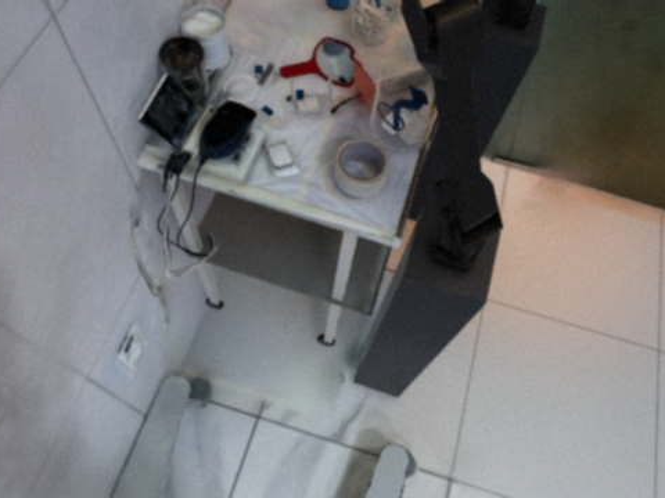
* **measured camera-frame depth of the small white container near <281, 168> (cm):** 92.0
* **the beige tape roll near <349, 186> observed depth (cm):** 90.1
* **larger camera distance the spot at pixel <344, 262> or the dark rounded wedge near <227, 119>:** spot at pixel <344, 262>
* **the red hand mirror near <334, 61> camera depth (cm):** 105.6
